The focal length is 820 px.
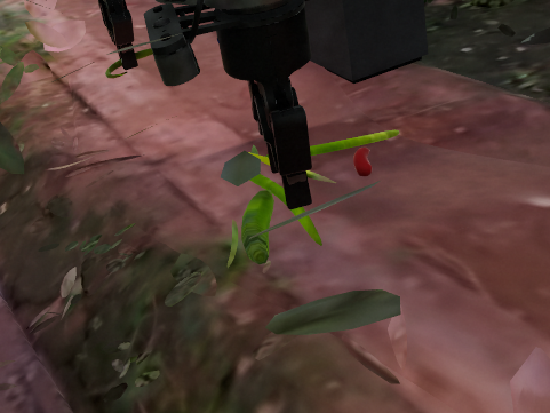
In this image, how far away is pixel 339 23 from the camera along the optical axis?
113.9 centimetres

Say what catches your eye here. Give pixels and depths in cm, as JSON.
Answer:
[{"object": "long green pepper", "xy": [324, 148], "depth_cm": 98.8}]

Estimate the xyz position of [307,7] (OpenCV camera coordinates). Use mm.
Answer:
(47, -293, 1209)

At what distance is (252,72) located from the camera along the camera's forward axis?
0.661 meters

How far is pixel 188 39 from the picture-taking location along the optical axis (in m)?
0.626

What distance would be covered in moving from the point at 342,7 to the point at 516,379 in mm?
645

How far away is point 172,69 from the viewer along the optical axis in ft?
2.029

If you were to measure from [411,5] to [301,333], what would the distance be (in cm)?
93.0

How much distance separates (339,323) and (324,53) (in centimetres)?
94.7

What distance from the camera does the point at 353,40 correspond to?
114.0 centimetres

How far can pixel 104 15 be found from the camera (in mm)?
1172

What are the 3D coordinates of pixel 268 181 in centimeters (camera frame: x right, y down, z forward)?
(-0.8, -2.8, 92.6)

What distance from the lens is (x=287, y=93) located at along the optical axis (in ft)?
2.192

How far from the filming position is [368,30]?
1145 millimetres
